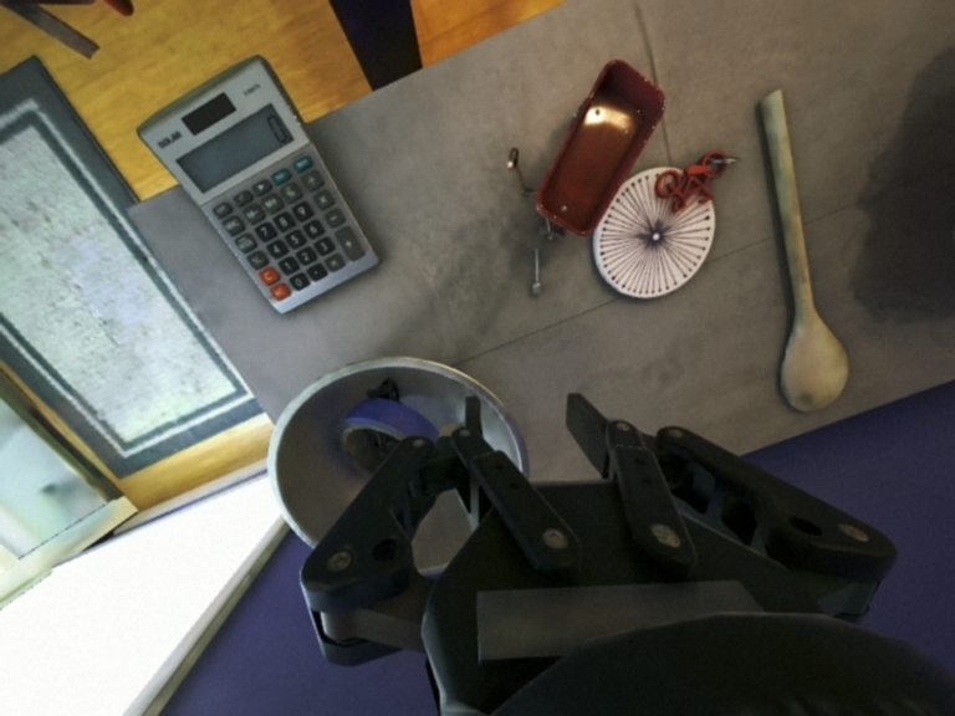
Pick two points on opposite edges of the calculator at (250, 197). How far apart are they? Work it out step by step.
Real size ~ 10.1 cm
Edge pixels: (211, 221), (323, 154)
Apparent size = sqrt((323 - 211)**2 + (221 - 154)**2) = 131 px
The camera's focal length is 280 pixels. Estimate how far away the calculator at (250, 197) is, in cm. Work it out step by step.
Depth = focal length * real size / apparent size = 280 * 10.1 / 131 = 21.6 cm
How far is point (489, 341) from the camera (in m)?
0.27
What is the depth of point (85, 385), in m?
1.01
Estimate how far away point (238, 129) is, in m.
0.20
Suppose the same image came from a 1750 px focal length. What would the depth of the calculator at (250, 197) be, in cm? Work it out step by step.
Depth = focal length * real size / apparent size = 1750 * 10.1 / 131 = 134.9 cm
